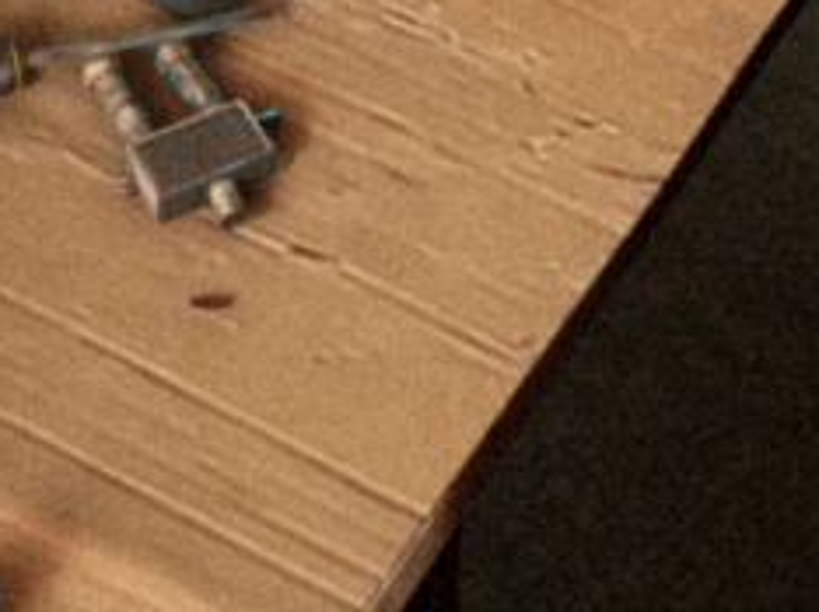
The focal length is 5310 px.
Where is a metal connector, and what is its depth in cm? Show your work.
Position in the image: (180, 173)
Endpoints: (84, 74), (249, 188)
Size in pixels = √((249 - 84)² + (188 - 74)²) = 201 px
Physical size ≈ 6.3 cm
Depth = focal length · physical size / size in pixels = 5310 · 6.3 / 201 = 166.4 cm
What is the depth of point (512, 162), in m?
1.618
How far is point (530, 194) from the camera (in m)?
1.611
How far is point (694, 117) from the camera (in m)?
1.628
